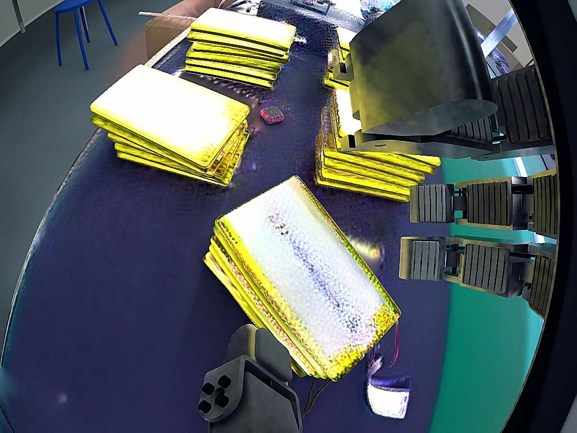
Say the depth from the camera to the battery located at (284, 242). 138 millimeters
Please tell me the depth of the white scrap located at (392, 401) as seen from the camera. 173 millimeters
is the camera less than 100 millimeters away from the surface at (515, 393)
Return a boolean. false
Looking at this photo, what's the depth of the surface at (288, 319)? 122 millimeters
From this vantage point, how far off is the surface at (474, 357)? 223 millimeters
